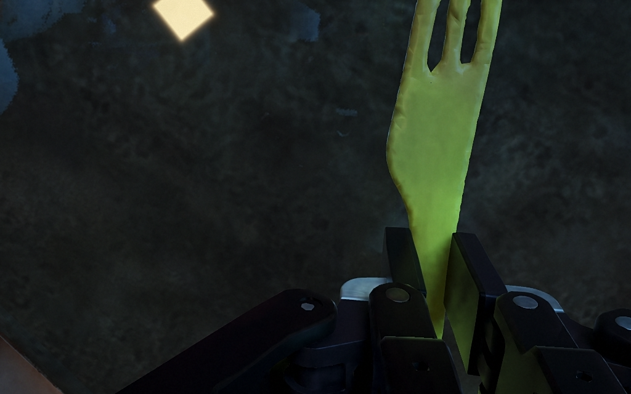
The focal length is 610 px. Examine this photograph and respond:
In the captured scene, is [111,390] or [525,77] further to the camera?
[111,390]

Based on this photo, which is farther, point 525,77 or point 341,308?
point 525,77

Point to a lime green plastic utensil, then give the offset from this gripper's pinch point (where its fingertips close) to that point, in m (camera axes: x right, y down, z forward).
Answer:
(427, 125), offset (-0.002, -0.037, -0.018)

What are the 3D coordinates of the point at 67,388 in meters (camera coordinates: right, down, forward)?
(-0.110, 0.085, 0.268)

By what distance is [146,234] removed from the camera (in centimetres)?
24.1

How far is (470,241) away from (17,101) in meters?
0.17

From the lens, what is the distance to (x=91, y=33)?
0.705ft

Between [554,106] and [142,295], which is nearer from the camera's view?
[554,106]

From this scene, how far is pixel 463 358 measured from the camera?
0.477 ft

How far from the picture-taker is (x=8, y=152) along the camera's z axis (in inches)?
9.09

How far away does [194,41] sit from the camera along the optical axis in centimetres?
21.5

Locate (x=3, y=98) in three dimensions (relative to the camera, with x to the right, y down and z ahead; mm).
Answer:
(-115, -36, 224)

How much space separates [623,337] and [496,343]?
0.93 inches

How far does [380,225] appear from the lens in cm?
23.7

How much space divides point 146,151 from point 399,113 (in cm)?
11.4

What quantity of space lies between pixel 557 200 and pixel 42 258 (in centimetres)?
20.5

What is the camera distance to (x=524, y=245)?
23.9cm

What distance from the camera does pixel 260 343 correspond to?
0.352 ft
